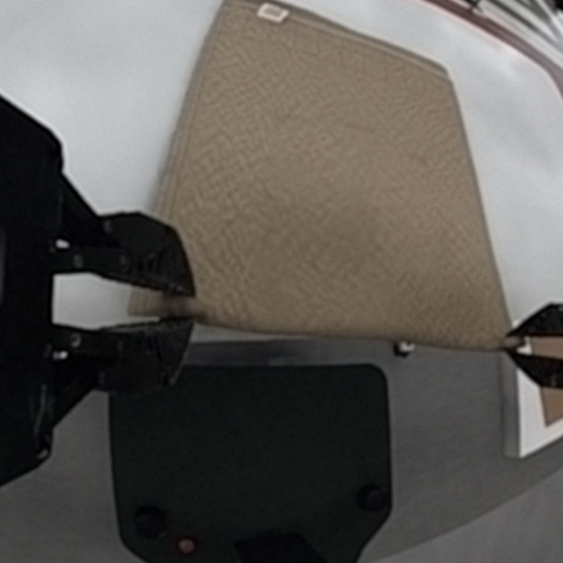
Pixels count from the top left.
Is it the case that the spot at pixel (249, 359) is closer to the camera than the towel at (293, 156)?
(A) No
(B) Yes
(A)

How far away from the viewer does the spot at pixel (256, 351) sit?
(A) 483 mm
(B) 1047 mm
(B)

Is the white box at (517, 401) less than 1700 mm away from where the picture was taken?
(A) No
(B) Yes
(B)

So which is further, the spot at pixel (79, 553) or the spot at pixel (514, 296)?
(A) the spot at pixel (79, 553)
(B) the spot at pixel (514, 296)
(A)

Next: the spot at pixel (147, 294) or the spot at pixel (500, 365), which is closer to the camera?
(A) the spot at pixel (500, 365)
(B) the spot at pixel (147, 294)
(B)

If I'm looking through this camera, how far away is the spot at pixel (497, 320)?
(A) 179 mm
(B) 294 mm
(B)

